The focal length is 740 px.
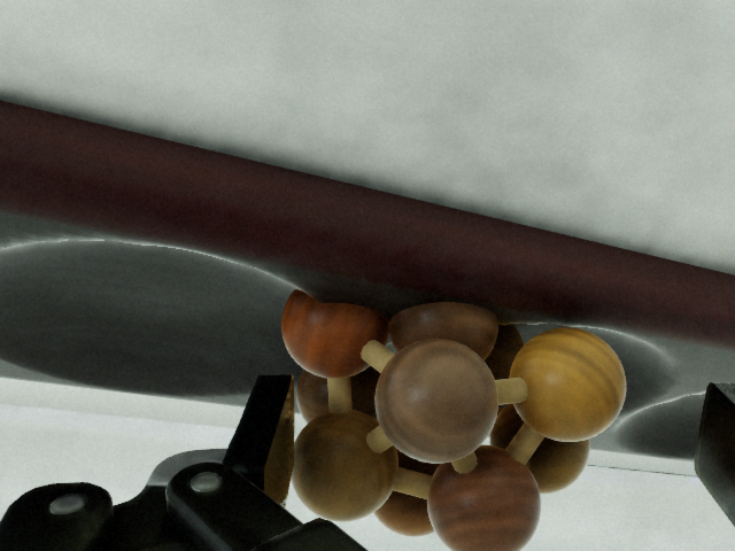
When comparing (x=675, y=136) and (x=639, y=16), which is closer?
(x=639, y=16)

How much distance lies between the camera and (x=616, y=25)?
10.7 centimetres

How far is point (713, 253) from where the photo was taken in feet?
0.55

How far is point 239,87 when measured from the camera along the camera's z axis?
12.0 cm

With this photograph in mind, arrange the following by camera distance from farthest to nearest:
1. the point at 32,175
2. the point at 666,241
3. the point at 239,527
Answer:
the point at 666,241
the point at 32,175
the point at 239,527

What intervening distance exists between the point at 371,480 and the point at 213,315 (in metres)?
0.06

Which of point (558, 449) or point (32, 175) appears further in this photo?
point (558, 449)

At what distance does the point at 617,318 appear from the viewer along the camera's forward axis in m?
0.16

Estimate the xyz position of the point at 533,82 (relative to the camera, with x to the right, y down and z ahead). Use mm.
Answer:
(26, -31, 118)

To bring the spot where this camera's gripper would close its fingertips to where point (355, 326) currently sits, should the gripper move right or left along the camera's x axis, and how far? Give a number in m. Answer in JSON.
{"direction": "left", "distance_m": 0.030}

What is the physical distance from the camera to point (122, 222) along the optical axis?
12.8 centimetres

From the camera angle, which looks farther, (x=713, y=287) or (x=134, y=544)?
(x=713, y=287)

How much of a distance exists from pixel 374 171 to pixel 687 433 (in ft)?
0.63

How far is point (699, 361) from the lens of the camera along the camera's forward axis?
0.19 meters

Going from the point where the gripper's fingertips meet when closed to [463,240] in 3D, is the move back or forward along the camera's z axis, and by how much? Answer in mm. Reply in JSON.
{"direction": "back", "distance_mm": 20}

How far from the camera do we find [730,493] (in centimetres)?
14.1

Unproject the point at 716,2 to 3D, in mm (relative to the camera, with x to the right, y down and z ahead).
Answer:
(48, -38, 103)

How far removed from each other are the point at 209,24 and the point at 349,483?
0.09 metres

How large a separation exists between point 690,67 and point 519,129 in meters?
0.03

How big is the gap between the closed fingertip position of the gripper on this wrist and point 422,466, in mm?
28

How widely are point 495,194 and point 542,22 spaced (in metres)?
0.05

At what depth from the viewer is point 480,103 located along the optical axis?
0.404ft

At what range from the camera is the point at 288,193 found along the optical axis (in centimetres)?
13.6

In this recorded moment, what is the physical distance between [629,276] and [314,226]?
7.2 centimetres

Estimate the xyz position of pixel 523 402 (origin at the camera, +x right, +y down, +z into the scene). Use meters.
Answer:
(0.032, 0.026, 0.155)

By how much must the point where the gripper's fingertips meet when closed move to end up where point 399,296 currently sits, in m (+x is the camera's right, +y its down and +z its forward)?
(-0.021, -0.022, -0.015)

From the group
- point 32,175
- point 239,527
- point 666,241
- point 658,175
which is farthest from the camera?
point 666,241
